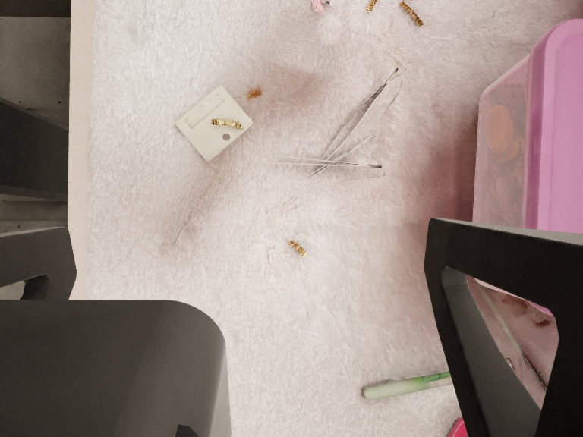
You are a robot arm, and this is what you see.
Input: How far is the white earring card @ 197,121 located from the translucent pink plastic box @ 501,125?
Output: 226 mm
Input: How far is the green tube @ 427,384 located from the surface at 285,152?
Output: 212 mm
Input: How far is the surface at 254,302 located from the surface at 544,217?
Output: 220 mm
Input: How far is the surface at 252,271 located from the surface at 57,231?
Output: 300 mm
Input: How far is the surface at 294,30 located from the surface at 227,133?
Output: 98 mm
Input: Which is nearest the camera out of the translucent pink plastic box @ 501,125 and the surface at 57,231?
Output: the surface at 57,231
Input: the camera and the green tube @ 427,384 more than 600 mm apart?
Output: no
